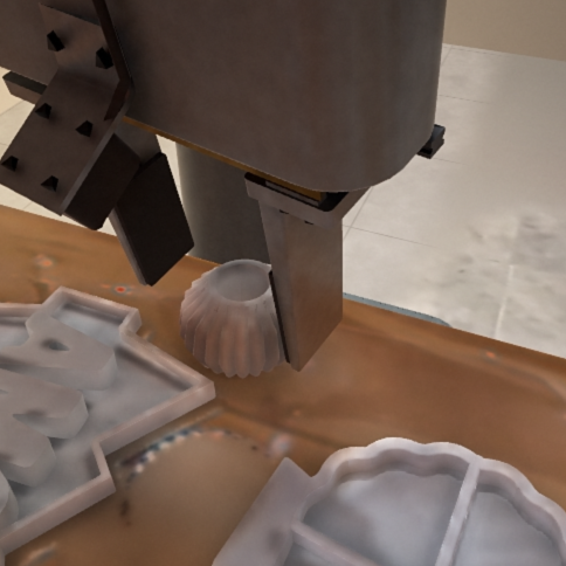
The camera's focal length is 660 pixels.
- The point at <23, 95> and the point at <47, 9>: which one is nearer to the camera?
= point at <47, 9>
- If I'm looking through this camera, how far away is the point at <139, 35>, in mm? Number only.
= 148
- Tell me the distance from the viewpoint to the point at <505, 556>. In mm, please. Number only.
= 206
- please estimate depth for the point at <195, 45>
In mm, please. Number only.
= 138
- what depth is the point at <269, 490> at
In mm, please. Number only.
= 215
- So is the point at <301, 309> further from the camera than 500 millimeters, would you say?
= no
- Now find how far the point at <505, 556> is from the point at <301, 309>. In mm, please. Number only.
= 101
